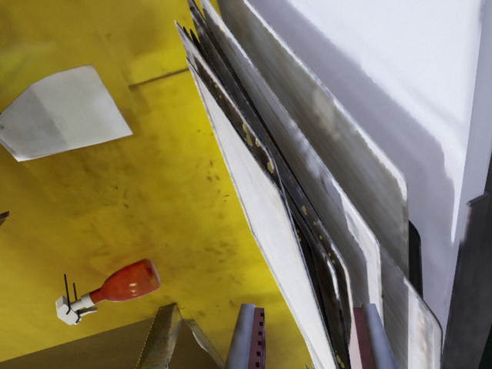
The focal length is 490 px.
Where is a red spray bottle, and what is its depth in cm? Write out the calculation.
Location: (132, 279)
Edge pixels: (57, 313), (157, 271)
Span in the image = √((157 − 57)² + (313 − 271)²) = 108 px
Actual span ≈ 21.7 cm
Distance from the camera = focal length × actual span ÷ span in the image = 490 × 21.7 ÷ 108 = 98.5 cm
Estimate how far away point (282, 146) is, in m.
0.460
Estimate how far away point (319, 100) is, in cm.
37.3
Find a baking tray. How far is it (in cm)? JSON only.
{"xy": [255, 180], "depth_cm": 47.1}
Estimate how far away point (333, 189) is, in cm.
33.9
